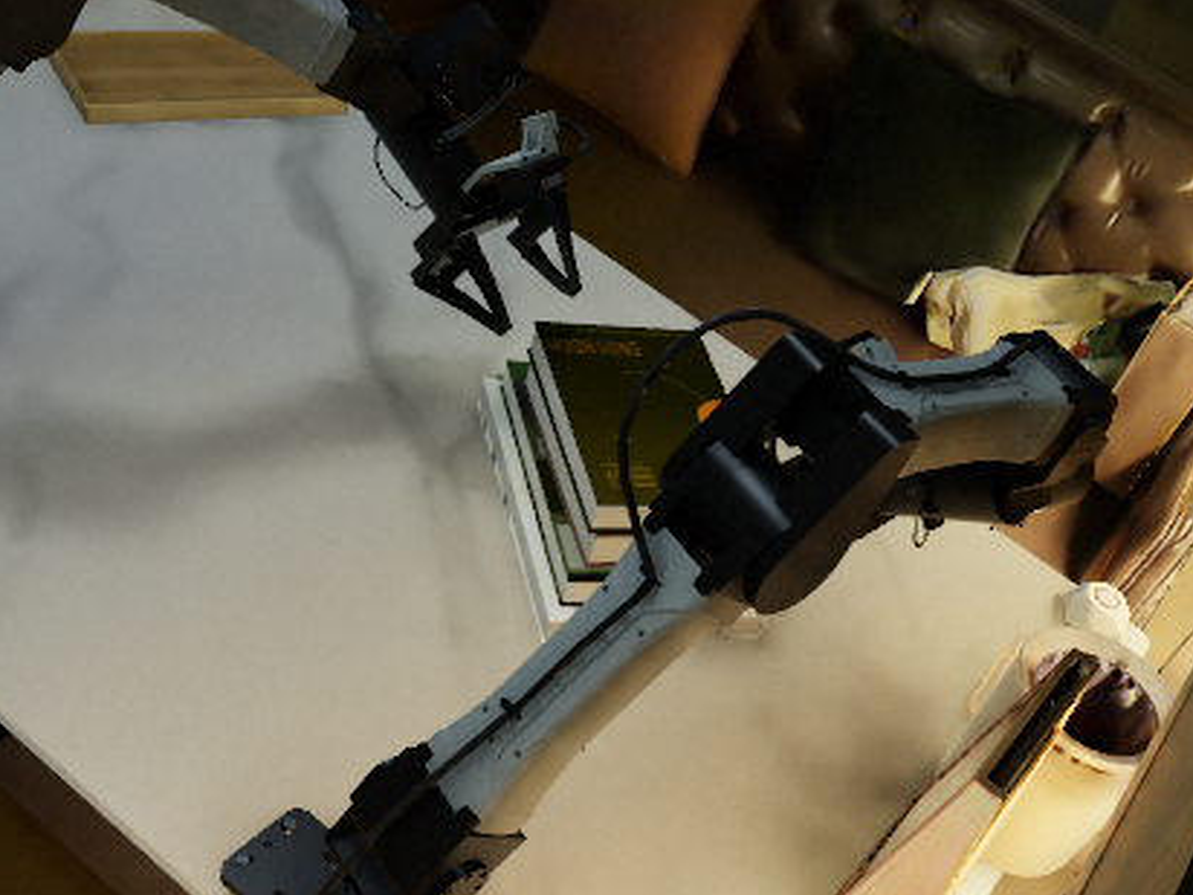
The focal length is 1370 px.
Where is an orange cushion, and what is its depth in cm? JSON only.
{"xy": [632, 10], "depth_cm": 218.5}
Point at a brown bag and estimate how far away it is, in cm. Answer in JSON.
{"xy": [1139, 418], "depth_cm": 193.6}
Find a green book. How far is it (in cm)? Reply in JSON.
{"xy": [542, 490], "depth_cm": 111.2}
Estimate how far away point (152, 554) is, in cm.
102.3
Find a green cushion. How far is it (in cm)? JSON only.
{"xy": [916, 195], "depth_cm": 209.3}
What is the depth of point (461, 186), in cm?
107.5
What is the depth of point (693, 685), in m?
1.106
